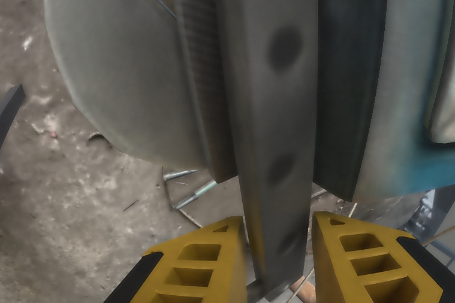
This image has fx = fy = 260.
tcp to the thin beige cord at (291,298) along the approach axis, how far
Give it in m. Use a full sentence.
Along the tool axis, the thin beige cord at (291,298) sits beyond the tool tip by 0.145 m.
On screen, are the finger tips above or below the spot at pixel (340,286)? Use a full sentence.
In the frame, the finger tips are above the spot at pixel (340,286).
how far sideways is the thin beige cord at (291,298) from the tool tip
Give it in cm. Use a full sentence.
The lateral offset of the thin beige cord at (291,298) from the gripper fingertips is 4.7 cm to the right.
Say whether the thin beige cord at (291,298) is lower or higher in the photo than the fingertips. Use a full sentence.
In the photo, the thin beige cord at (291,298) appears lower than the fingertips.
